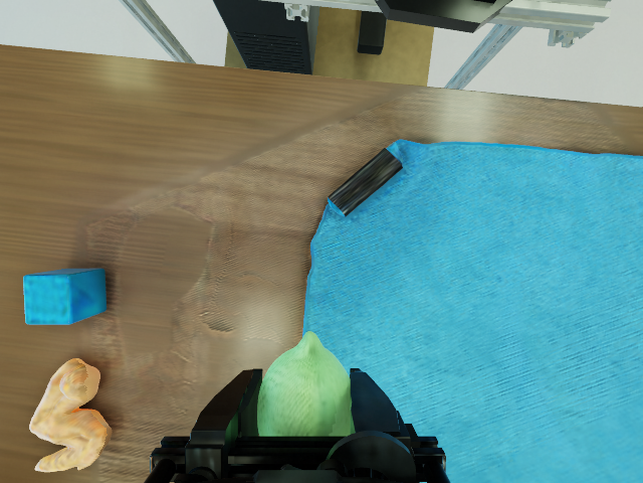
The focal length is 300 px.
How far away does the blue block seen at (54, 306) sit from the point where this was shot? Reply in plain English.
Its depth is about 17.5cm.
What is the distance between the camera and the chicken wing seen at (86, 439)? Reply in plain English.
19.5cm.
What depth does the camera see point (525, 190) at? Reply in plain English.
Depth: 19.4cm.
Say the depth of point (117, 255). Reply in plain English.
20.4cm.
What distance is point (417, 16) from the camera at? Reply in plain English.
It's about 23.9cm away.
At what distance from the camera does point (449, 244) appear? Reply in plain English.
Somewhere near 19.6cm.
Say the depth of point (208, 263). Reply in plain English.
I'd say 20.3cm.
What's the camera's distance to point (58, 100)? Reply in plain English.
That's 20.0cm.
